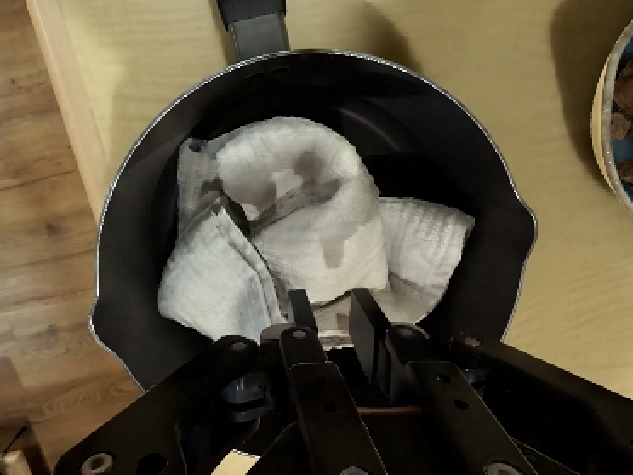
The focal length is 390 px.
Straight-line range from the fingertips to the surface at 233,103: 14 cm.
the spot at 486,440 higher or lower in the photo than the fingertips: Lower.
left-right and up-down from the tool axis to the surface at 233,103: 4 cm to the left / 9 cm up.
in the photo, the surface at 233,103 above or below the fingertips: Above.
